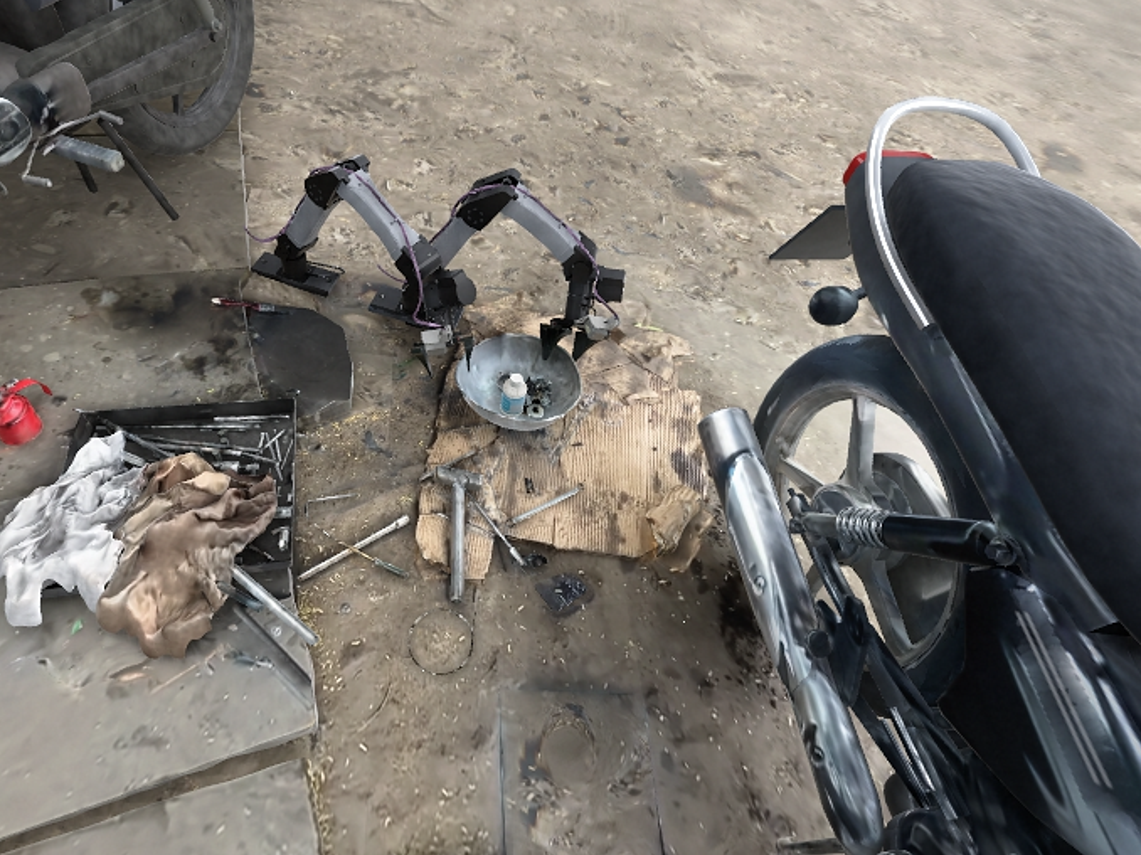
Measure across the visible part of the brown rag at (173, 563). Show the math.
True size ≈ 30.5 cm
Edges: (136, 636), (222, 469)
Size in the image = √((222 − 136)² + (636 − 469)²) = 188 px
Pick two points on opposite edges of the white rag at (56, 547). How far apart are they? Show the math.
True size ≈ 37.3 cm
Edges: (18, 625), (115, 432)
Size in the image = √((115 − 18)² + (625 − 432)²) = 216 px
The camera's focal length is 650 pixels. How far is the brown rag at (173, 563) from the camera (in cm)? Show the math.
Depth = focal length × true size / size in the image = 650 × 30.5 / 188 = 105.5 cm
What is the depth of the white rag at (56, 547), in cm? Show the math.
Depth = focal length × true size / size in the image = 650 × 37.3 / 216 = 112.2 cm
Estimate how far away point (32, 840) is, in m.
0.92
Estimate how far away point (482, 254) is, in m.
1.90
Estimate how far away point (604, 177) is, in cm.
221.6
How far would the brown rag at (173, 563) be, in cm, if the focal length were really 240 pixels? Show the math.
Depth = focal length × true size / size in the image = 240 × 30.5 / 188 = 38.9 cm
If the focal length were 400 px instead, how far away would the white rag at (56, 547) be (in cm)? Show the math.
Depth = focal length × true size / size in the image = 400 × 37.3 / 216 = 69.1 cm
